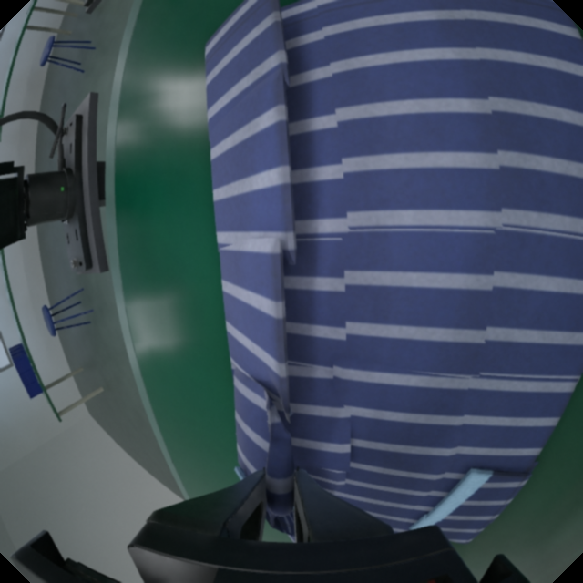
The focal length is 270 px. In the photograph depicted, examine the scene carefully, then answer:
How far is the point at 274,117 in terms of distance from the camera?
90 mm

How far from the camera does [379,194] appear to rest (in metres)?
0.11

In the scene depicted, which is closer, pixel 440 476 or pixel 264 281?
pixel 264 281

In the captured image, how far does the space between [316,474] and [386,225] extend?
0.593 feet

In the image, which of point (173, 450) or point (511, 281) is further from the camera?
point (173, 450)

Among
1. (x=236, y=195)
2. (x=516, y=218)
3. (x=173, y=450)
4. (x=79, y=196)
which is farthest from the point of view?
(x=173, y=450)

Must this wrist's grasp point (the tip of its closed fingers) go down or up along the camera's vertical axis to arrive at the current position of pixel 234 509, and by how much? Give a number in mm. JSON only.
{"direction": "up", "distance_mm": 32}

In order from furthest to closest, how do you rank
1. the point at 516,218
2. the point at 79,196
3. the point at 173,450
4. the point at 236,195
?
the point at 173,450
the point at 79,196
the point at 236,195
the point at 516,218

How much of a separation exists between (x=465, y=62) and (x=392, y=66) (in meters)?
0.04

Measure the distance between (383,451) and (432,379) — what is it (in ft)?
0.20

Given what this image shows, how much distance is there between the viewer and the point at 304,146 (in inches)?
4.66

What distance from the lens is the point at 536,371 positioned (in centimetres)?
9.4

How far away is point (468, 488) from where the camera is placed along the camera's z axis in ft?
0.40

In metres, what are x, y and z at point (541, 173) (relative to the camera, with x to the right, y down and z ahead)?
(0.108, -0.051, 0.073)

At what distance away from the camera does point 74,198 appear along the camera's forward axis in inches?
8.86

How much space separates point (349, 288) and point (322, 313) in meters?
0.02

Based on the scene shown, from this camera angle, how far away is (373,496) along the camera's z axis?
0.17 meters

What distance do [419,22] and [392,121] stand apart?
6.1cm

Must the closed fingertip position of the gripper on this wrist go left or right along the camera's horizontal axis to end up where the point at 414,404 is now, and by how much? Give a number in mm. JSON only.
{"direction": "right", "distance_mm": 73}

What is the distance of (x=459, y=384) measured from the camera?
116mm

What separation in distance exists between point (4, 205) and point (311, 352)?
0.31 meters

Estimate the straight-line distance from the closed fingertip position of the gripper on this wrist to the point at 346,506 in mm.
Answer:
61

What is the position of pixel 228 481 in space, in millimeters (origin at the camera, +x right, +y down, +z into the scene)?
(-78, 235, 270)

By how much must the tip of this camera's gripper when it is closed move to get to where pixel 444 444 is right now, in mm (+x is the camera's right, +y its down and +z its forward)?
(98, 2, 19)

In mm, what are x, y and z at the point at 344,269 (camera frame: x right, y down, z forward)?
(26, -11, 129)

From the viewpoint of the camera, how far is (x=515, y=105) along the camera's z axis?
68 mm

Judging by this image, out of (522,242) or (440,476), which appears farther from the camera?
(440,476)
